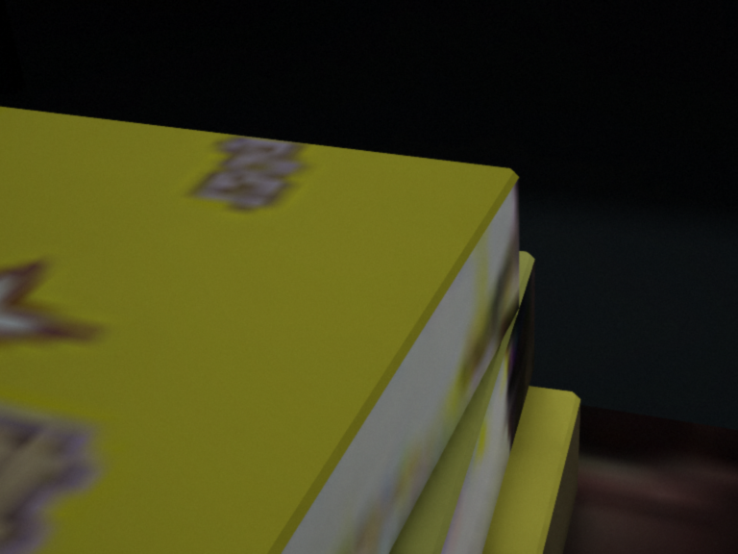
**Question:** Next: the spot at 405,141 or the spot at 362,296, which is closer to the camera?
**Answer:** The spot at 362,296

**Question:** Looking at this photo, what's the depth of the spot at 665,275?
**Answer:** 1.37 meters

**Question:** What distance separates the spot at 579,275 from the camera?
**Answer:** 1.38 meters

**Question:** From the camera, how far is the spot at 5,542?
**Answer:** 0.14 meters

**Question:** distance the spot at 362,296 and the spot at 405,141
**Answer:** 1.56 meters

